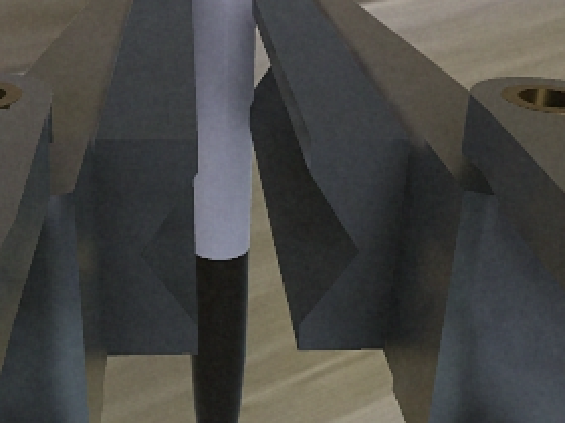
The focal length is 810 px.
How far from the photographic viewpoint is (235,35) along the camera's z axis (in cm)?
11.1

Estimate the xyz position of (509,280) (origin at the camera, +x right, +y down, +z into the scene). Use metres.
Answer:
(0.014, 0.004, 0.052)

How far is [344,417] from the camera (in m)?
0.29

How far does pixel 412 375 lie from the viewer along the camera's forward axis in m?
0.06

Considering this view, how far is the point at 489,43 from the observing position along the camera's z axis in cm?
25.8

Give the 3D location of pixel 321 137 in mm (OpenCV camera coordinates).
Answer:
(3, -6, 61)

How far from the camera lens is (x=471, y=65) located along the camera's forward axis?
257mm

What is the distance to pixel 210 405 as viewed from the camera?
0.14m

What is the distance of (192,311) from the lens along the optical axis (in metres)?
0.07

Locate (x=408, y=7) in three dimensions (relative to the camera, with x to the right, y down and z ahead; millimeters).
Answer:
(36, -59, 235)

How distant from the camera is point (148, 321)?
6.6 cm

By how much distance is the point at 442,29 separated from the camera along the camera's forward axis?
0.24m
